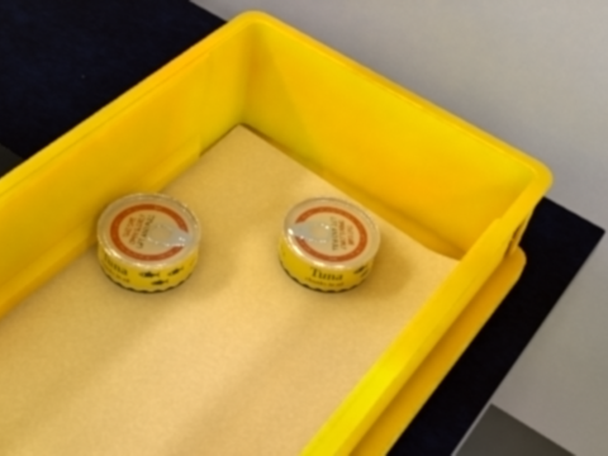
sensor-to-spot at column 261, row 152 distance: 85.5 cm
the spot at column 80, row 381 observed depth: 68.1 cm
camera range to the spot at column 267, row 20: 81.0 cm
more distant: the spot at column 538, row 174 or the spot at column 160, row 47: The spot at column 160, row 47
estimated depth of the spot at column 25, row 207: 66.6 cm
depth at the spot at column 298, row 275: 76.0 cm
